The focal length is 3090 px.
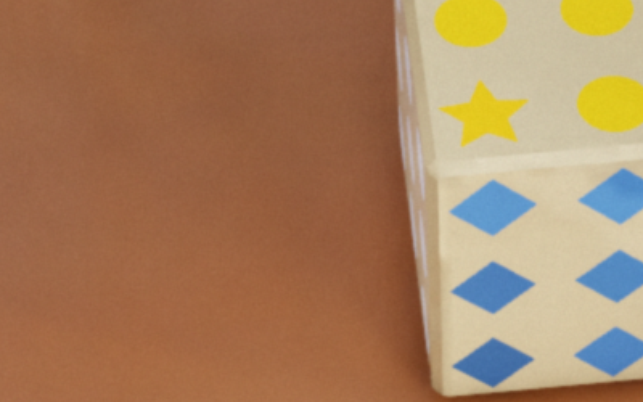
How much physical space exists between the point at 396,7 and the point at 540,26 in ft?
0.119

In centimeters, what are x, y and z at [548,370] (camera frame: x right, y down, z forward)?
(3.4, 2.5, 46.5)

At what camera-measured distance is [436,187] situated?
43.0 centimetres

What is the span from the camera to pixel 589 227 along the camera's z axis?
0.439 metres

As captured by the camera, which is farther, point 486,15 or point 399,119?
point 399,119

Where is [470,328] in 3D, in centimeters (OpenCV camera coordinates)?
(2.2, 1.9, 45.5)

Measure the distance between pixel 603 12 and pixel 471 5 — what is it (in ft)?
0.062

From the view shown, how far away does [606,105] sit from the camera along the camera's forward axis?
17.05 inches

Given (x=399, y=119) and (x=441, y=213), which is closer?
(x=441, y=213)

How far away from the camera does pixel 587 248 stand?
44.3 centimetres

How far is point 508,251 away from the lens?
0.442m

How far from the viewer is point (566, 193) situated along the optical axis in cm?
43.3

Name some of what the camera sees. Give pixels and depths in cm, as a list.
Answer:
- patterned beige block (598, 158): 42.8 cm

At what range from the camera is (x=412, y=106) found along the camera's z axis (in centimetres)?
45.1

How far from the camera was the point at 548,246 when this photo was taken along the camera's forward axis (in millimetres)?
442
